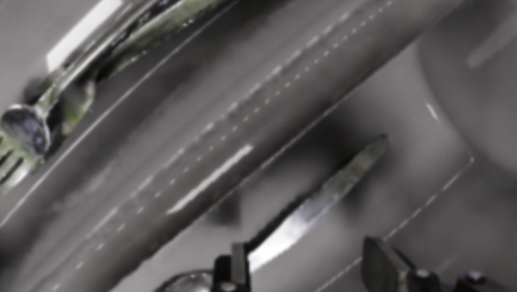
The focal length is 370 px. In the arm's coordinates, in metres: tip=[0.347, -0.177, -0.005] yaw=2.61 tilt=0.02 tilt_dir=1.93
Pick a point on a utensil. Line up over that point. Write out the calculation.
Utensil: pixel (160, 24)
Spot straight below the gripper: (295, 239)
Offset right in the picture: about -0.061 m
Offset up in the picture: about 0.104 m
Picture right, in the arm's axes = (cos(yaw), sin(yaw)) = (cos(2.61), sin(2.61)) = (-0.862, 0.507)
Picture up, in the arm's axes = (-sin(yaw), cos(yaw)) = (-0.507, -0.862)
Move = offset right * picture right + offset up * picture up = -0.061 * (-0.862, 0.507) + 0.104 * (-0.507, -0.862) = (0.000, -0.121) m
New position = tip + move = (0.347, -0.177) + (0.000, -0.121) = (0.347, -0.298) m
Distance to move = sqrt(0.000^2 + (-0.121)^2) = 0.121 m
Lined up before the move (within 0.02 m)? 0.121 >= 0.02, so no
